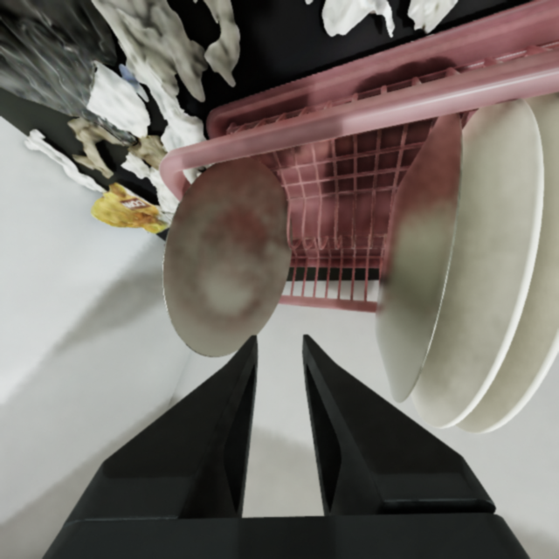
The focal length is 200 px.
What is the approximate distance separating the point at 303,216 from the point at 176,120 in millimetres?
181

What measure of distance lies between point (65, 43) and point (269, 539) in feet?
1.269

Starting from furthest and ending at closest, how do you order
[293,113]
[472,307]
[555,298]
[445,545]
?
[293,113] > [472,307] > [555,298] > [445,545]

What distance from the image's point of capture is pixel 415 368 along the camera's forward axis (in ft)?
0.364

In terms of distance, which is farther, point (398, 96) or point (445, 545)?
point (398, 96)

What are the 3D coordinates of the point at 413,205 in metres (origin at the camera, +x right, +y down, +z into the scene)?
(0.081, -0.045, 0.123)

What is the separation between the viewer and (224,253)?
24.3 centimetres

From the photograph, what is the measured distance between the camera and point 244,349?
0.089 metres

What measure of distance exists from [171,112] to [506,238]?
0.954 feet

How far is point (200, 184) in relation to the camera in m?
0.173

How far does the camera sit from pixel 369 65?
0.539 feet

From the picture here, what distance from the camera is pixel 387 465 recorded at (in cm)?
3.7

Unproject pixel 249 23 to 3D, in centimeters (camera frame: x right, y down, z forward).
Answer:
(-2.6, -21.9, 17.4)

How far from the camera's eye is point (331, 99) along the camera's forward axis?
205 millimetres

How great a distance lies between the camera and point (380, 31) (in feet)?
0.533

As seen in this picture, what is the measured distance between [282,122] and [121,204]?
14.95 inches
